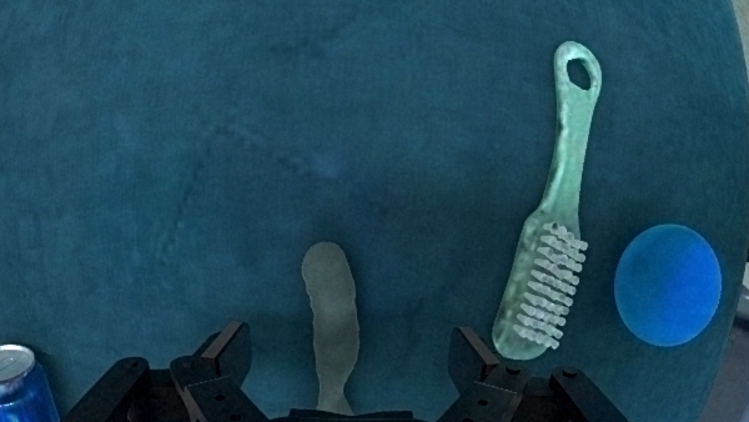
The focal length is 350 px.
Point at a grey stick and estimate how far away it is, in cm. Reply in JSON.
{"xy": [327, 285], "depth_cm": 13.9}
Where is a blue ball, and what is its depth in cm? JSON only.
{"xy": [672, 267], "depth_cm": 11.2}
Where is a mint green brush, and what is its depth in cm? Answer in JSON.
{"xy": [534, 260], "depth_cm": 15.1}
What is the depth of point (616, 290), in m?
0.147
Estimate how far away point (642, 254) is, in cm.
12.9
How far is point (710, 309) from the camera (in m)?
0.101
